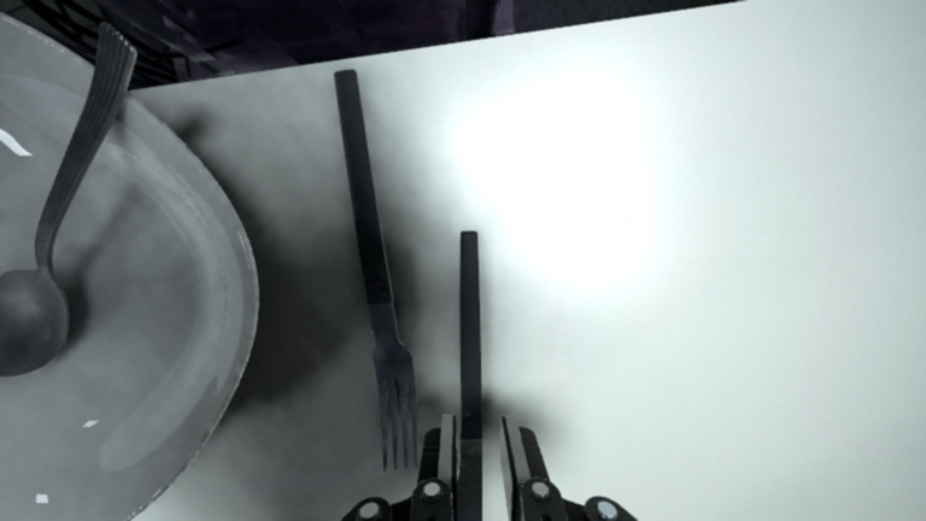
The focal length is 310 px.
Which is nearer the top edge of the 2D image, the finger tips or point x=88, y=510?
the finger tips

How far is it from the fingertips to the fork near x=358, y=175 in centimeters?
13.2 centimetres

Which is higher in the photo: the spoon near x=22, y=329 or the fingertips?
the spoon near x=22, y=329

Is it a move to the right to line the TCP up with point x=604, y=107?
yes

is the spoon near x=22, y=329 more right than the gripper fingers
no

